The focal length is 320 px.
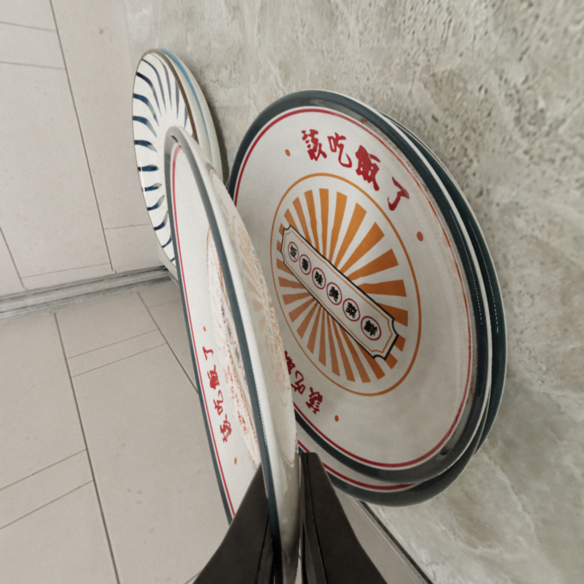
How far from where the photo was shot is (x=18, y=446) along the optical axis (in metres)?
0.321

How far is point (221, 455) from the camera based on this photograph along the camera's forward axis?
7.33 inches

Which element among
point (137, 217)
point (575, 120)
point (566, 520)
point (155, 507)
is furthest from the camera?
point (137, 217)

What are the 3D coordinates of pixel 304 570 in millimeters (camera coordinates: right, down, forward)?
(3, 66, 75)

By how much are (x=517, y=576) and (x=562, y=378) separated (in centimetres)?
11.1

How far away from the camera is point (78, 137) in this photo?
1.437ft

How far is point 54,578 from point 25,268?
1.323ft

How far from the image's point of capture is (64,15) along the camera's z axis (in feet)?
1.239

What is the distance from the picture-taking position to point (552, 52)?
98 millimetres

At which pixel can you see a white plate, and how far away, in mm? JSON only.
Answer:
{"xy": [235, 298], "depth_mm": 59}

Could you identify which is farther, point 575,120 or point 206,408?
point 206,408

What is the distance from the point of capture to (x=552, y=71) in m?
0.099

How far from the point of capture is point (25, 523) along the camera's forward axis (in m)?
0.269

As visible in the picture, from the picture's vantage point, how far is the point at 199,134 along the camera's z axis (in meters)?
0.236

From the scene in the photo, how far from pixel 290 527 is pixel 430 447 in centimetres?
7.7

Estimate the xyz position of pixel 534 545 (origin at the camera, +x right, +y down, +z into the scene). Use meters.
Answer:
(0.109, 0.114, 0.142)

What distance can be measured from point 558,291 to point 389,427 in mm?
86

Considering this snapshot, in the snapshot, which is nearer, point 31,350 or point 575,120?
point 575,120
